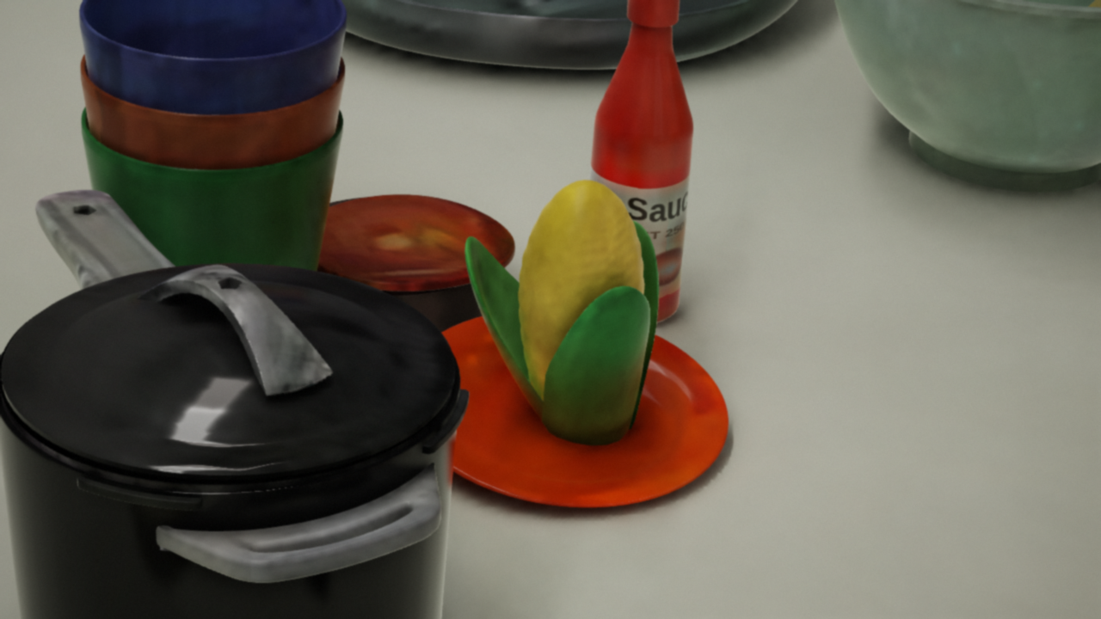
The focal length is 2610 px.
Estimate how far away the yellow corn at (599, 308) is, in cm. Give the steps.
Physical span: about 5.2 cm
Edge pixels: (503, 359), (658, 278)
Span in pixels = sqrt((658 - 503)^2 + (359 - 278)^2) = 175 px
Distance from the camera = focal length * physical span / span in pixels = 2610 * 5.2 / 175 = 77.6 cm
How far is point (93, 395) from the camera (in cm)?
61.5
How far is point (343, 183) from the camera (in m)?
0.937
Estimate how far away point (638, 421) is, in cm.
78.9
